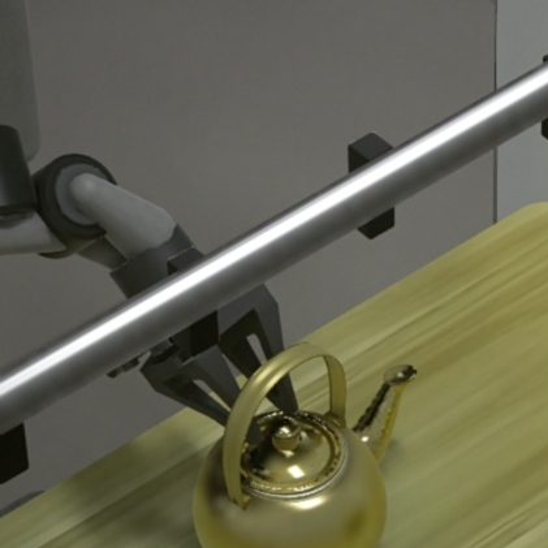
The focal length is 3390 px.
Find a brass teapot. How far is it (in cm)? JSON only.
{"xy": [300, 536], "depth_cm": 221.4}
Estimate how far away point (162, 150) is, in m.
3.724
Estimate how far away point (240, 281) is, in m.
1.283
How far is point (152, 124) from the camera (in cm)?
375.6
